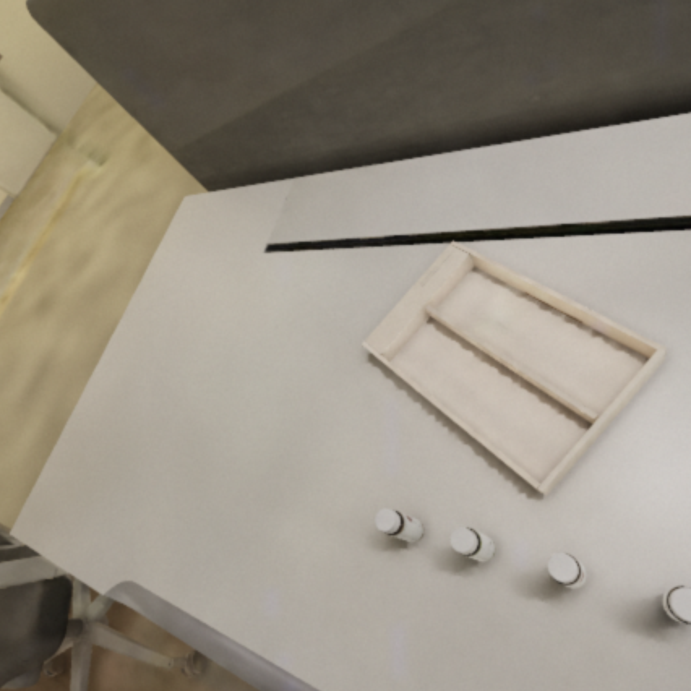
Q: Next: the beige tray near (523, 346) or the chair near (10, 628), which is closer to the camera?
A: beige tray
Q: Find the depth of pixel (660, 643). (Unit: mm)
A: 358
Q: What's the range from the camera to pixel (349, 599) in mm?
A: 497
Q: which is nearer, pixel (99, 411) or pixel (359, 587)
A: pixel (359, 587)
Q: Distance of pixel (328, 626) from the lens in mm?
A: 495
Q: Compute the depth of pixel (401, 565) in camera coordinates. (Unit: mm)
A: 486
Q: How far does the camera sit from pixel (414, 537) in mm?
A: 472
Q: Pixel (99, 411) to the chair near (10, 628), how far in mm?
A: 727
